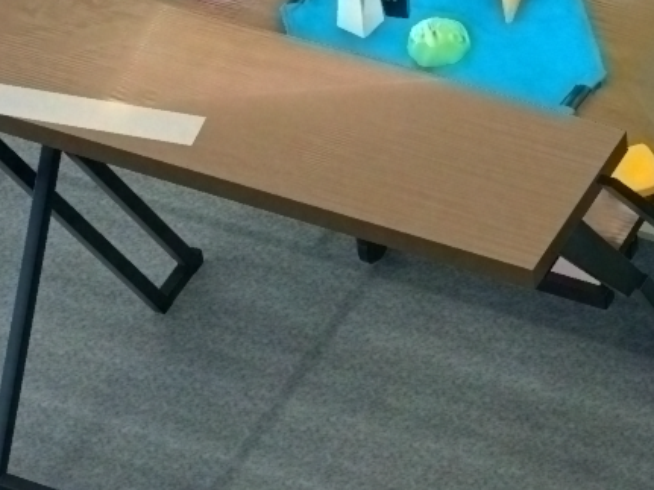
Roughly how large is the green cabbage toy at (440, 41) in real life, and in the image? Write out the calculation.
Physical size: about 6.2 cm
Opposite edges: (408, 41), (470, 41)
Size in the image = 470 - 408 = 62 px
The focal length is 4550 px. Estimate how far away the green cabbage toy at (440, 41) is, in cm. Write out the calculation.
Distance = focal length * physical size / size in the image = 4550 * 6.2 / 62 = 455.0 cm
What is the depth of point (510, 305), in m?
5.292
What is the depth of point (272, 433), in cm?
516.9
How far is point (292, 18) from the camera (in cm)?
457.5
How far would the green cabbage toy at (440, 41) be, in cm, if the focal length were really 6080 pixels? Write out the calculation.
Distance = focal length * physical size / size in the image = 6080 * 6.2 / 62 = 608.0 cm
